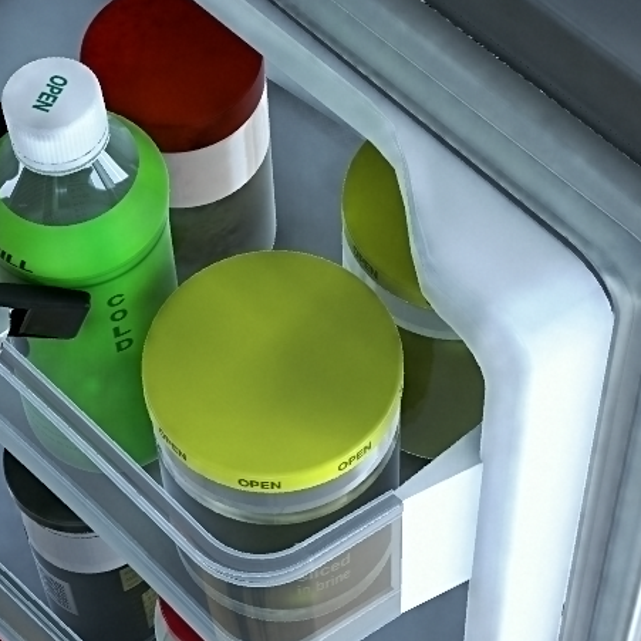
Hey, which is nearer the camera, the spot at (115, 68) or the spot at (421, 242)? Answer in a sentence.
That's the spot at (421, 242).

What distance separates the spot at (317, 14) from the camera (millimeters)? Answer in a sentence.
The spot at (317, 14) sits about 700 mm away.

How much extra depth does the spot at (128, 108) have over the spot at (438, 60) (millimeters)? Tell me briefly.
Looks like 111 mm.

